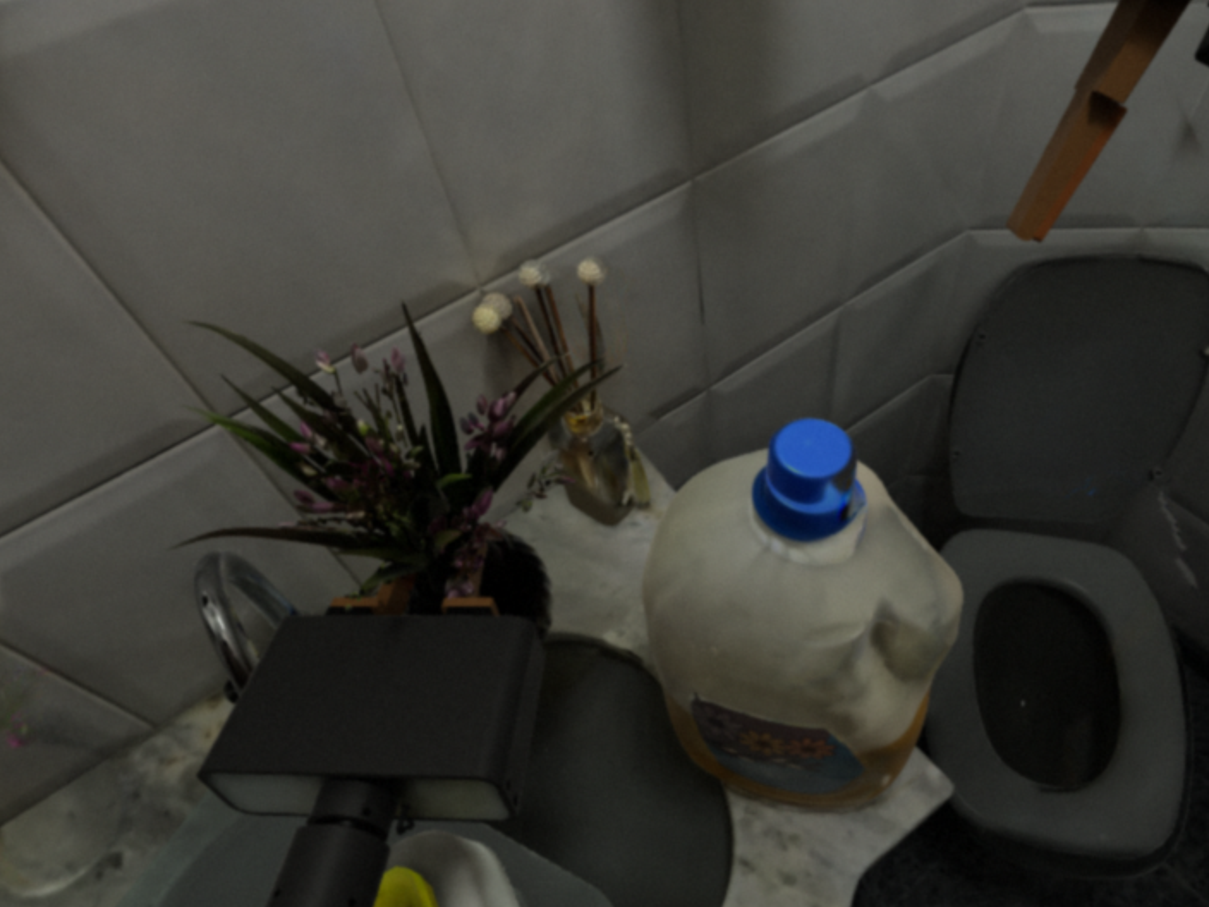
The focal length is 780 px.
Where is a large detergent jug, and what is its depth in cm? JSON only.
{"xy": [773, 663], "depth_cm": 40.6}
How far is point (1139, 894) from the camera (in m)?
1.25
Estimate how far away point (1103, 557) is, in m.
1.16
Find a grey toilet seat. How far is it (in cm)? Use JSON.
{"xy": [1120, 827], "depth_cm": 95.2}
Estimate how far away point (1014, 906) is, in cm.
125.8
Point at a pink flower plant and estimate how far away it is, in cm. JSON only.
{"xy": [435, 509], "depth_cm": 40.2}
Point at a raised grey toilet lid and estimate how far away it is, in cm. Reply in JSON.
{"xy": [1087, 380], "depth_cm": 107.8}
